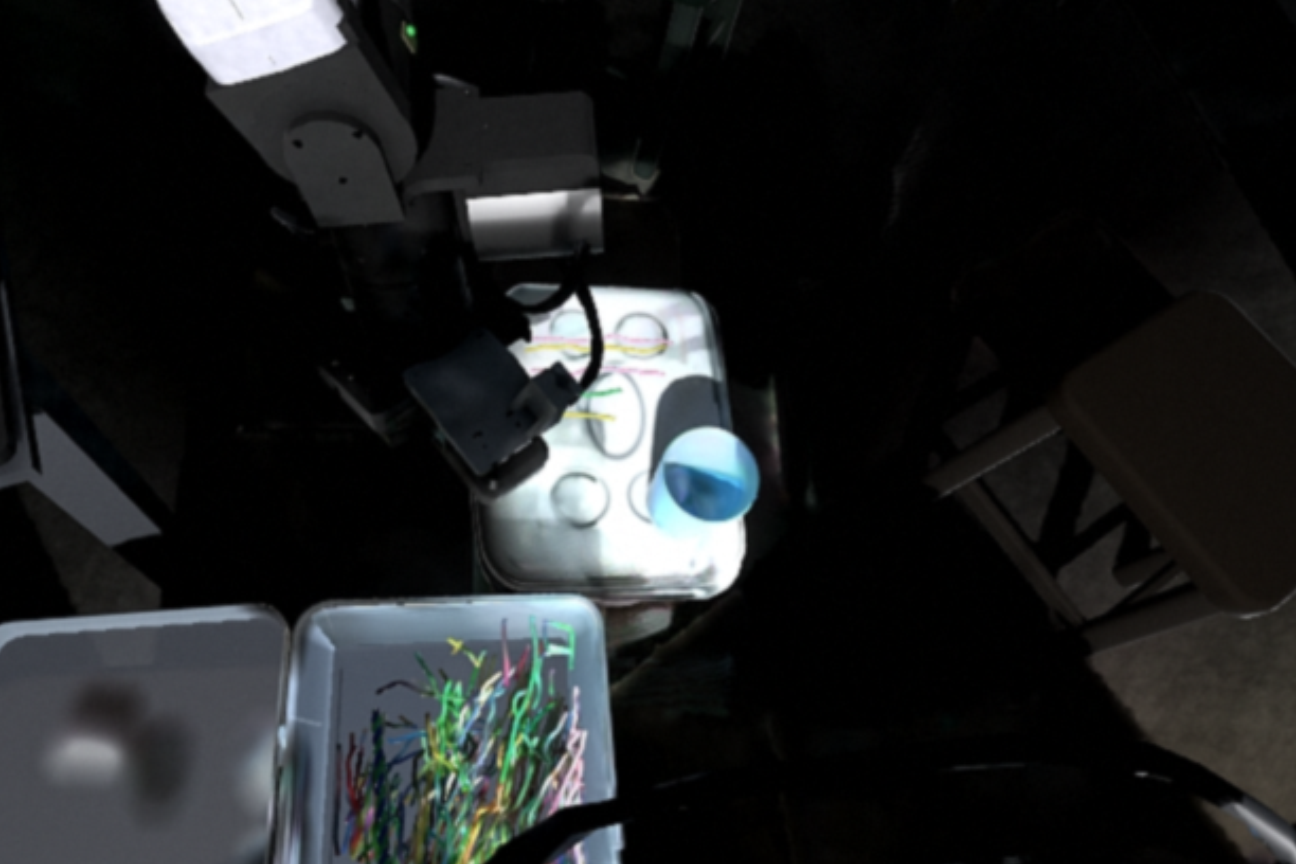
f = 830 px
Would a ruler show the light blue plastic cup as wider than 5 cm? True or false? -> True.
Guess how far the light blue plastic cup is from the lens. -> 64.7 cm.
